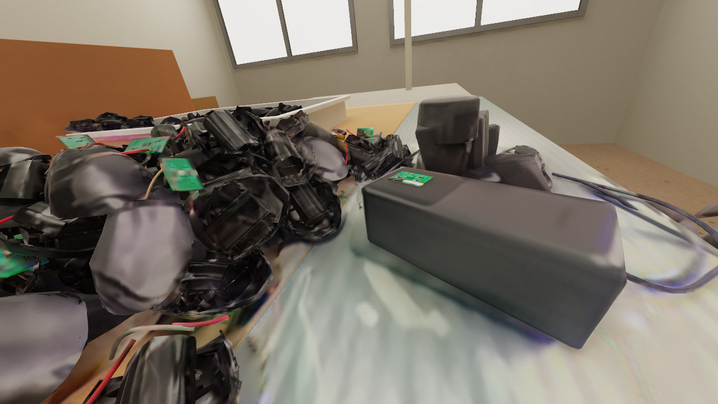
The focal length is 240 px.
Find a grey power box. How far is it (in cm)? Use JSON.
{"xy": [491, 237], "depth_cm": 11.1}
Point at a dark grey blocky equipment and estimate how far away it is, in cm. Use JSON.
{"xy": [459, 127], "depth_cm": 18.3}
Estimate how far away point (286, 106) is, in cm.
68.2
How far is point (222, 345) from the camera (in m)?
0.112
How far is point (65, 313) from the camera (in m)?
0.112
